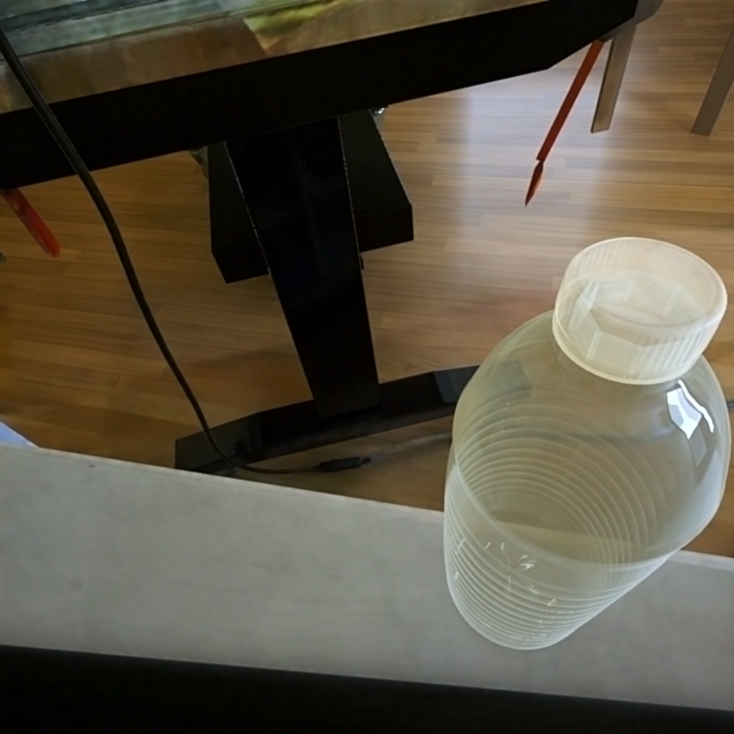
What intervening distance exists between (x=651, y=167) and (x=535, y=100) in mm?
486

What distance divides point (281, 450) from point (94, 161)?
522 millimetres

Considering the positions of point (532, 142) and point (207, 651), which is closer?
point (207, 651)

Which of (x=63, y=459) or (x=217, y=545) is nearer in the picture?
(x=217, y=545)

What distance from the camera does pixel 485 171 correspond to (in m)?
1.50

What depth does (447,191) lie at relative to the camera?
145.9cm

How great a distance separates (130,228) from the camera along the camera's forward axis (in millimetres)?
1516

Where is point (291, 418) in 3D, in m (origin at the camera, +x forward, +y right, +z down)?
(0.846, -0.124, 0.085)

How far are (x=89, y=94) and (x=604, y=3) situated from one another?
1.338ft

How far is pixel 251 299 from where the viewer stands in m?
1.28

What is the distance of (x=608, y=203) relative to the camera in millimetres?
1356

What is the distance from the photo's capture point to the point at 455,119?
1.69 m

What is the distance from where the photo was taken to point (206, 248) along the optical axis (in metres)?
1.42

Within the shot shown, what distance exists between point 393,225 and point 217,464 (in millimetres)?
598

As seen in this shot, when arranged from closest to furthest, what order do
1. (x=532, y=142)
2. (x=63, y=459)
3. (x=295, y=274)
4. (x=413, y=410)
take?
(x=63, y=459)
(x=295, y=274)
(x=413, y=410)
(x=532, y=142)

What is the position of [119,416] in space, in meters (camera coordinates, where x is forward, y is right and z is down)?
(1.111, -0.533, 0.106)

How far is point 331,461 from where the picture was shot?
95.4 cm
